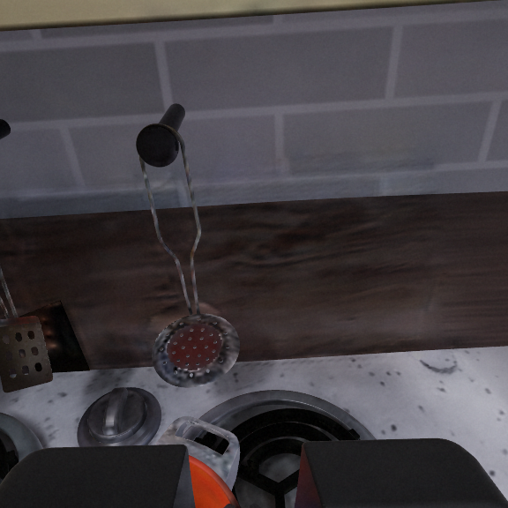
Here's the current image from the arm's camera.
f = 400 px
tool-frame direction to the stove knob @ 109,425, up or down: down
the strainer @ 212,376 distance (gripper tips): 3.4in
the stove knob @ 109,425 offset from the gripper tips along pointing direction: 3.9in
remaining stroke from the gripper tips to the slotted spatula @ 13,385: 3.4in
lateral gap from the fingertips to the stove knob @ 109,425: left by 3.1in
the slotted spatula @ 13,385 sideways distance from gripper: left by 4.9in
